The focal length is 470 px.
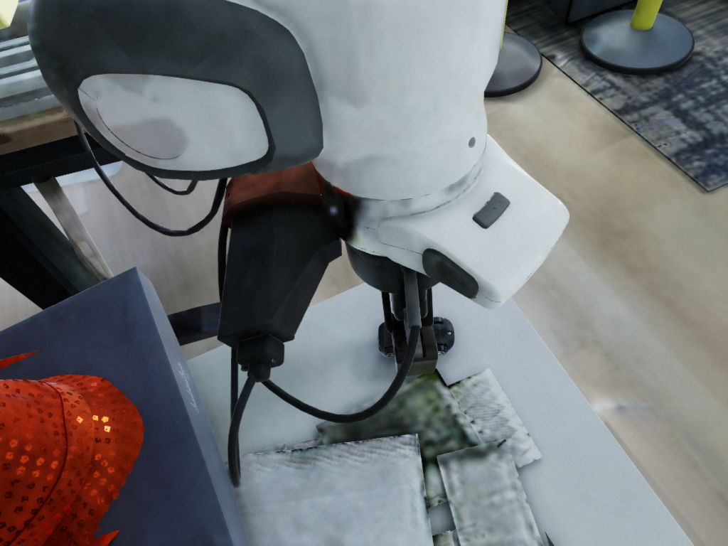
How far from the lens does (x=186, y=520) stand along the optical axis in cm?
32.3

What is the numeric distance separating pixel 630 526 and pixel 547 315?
787 mm

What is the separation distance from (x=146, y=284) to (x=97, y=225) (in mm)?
1161

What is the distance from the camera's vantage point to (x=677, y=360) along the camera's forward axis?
1002 millimetres

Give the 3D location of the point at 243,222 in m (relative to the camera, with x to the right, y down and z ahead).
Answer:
(-0.070, -0.030, 0.274)

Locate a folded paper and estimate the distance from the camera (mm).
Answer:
(486,470), 372 mm

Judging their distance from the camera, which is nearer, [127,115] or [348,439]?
[127,115]

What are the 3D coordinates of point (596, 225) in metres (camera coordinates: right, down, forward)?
(0.599, -0.124, 1.212)

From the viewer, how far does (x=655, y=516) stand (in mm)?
348

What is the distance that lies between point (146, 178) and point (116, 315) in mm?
1242

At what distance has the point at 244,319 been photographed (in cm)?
23.6

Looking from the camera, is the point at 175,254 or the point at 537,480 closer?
the point at 537,480

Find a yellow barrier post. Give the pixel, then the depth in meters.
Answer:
[606, 40], 1.535 meters

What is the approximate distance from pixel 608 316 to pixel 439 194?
1.020 meters

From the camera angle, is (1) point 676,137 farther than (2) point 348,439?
Yes

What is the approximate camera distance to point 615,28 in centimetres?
154.5

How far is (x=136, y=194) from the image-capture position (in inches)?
58.30

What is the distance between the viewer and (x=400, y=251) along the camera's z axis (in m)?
0.231

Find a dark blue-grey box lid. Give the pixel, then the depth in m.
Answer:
(180, 493), 0.333 m

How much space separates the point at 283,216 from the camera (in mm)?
265
